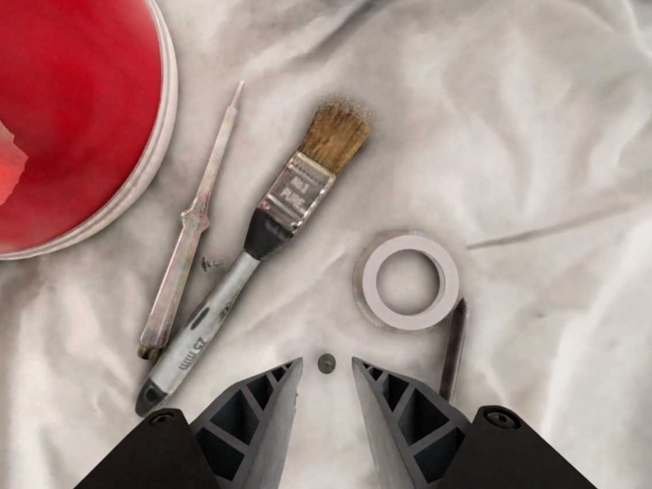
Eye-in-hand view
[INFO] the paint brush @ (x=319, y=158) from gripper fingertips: 0.093 m.
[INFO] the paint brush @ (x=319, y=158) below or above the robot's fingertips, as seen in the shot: Above.
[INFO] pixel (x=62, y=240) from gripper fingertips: 0.138 m.
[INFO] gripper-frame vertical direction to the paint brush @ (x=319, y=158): Up.
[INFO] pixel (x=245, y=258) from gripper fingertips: 0.060 m.
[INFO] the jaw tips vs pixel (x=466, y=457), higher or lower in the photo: Higher.
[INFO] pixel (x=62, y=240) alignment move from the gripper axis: 0.127 m left / 0.054 m up.
